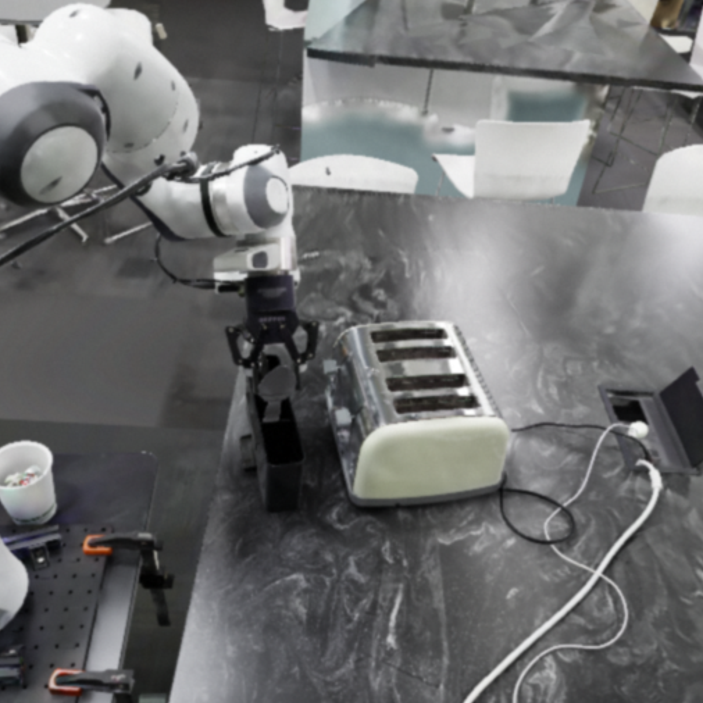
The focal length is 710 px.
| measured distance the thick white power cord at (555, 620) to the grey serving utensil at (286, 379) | 51 cm |
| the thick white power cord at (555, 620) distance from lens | 101 cm |
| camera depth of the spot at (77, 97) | 56 cm |
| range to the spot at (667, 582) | 108 cm |
